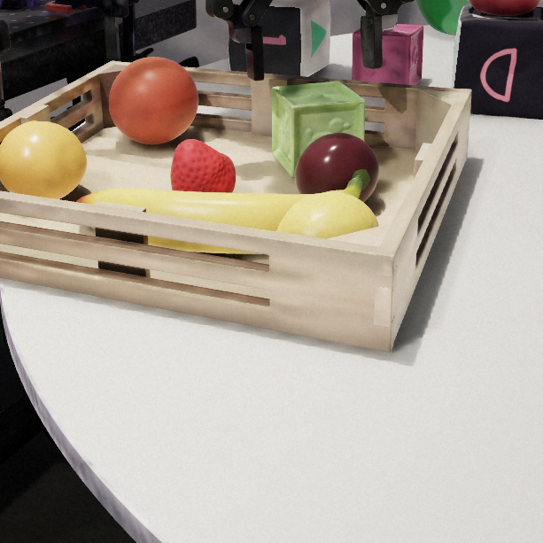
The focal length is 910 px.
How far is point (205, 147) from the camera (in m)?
0.591
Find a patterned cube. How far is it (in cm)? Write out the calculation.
Pixel: (519, 72)
Opposite edges: (513, 116), (519, 15)
Apparent span = √((519 − 513)² + (116 − 15)²) = 101 px
True span ≈ 8.4 cm
Distance from the camera = focal length × true span / apparent span = 910 × 8.4 / 101 = 75.7 cm
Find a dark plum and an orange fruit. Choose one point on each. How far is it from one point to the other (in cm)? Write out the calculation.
Dark plum: at (328, 166), depth ≈ 57.4 cm
Orange fruit: at (158, 96), depth ≈ 68.5 cm
Gap in the image plane ≈ 12.1 cm
Depth gap = 68.5 − 57.4 = 11.1 cm
Total distance = √(gap in the image plane² + depth gap²) = √(12.1² + 11.1²) = 16.4 cm
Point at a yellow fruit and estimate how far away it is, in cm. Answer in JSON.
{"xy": [29, 150], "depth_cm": 59.6}
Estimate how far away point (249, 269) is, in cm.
46.4
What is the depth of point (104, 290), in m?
0.508
